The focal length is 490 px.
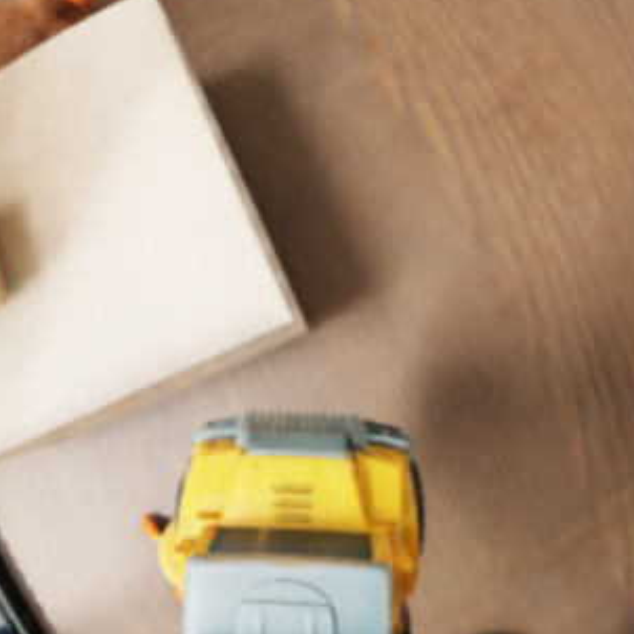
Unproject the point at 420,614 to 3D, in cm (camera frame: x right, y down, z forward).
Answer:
(6.5, 18.7, 26.8)

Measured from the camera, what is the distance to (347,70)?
29.8 cm

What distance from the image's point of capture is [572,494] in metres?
0.272

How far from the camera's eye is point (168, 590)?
273 millimetres

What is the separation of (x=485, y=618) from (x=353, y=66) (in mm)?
373

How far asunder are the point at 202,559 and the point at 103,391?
0.399 feet

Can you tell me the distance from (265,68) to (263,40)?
2.4 centimetres

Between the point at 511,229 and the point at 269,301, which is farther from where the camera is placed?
the point at 511,229

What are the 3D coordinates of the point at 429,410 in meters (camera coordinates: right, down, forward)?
(0.065, 0.054, 0.279)

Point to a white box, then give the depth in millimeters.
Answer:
(133,152), 190 millimeters

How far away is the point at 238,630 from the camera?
75mm

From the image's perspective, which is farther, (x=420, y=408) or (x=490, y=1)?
(x=490, y=1)

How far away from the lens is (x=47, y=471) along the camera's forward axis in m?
0.281

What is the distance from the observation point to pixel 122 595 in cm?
27.3

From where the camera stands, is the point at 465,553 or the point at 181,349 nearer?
the point at 181,349

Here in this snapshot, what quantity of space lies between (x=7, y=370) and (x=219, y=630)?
162mm

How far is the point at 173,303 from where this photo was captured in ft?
0.606

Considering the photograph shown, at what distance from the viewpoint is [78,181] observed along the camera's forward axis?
0.623ft
